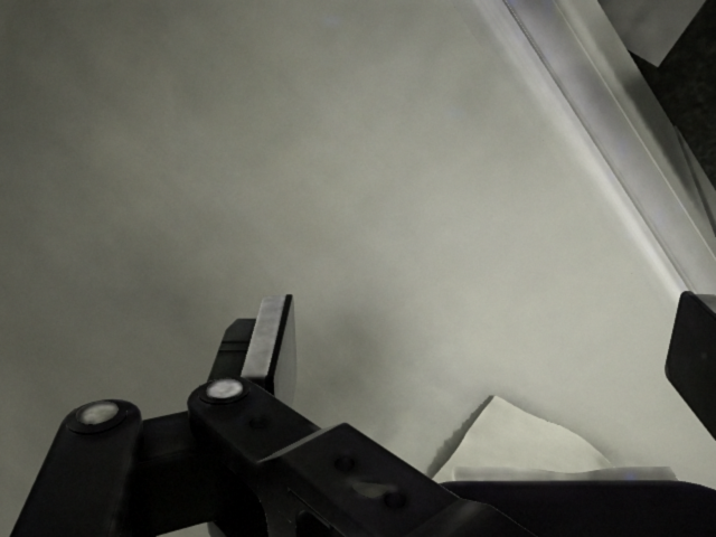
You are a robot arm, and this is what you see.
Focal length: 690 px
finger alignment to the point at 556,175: 0.051 m to the right, then 0.002 m up
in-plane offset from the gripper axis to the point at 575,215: 0.060 m to the right, then 0.014 m down
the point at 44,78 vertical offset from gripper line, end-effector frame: 0.032 m up
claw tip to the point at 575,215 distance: 0.130 m
